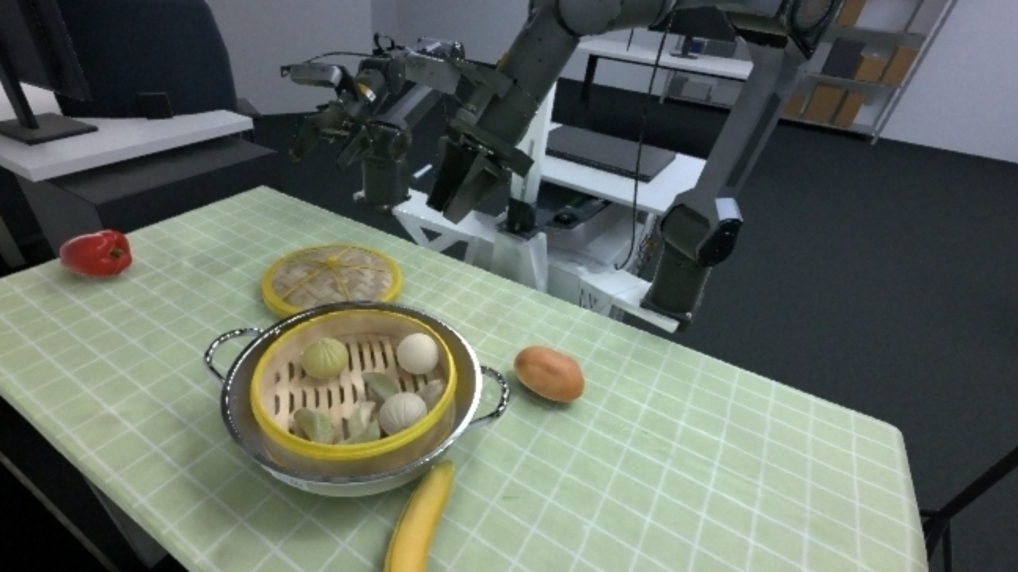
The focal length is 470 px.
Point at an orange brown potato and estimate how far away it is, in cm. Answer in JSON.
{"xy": [549, 374], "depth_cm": 58.3}
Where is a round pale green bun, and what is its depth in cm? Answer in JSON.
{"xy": [325, 352], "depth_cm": 53.9}
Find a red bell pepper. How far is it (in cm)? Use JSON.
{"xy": [79, 250], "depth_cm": 70.9}
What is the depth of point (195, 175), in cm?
129.3
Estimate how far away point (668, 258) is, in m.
0.698
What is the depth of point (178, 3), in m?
1.304
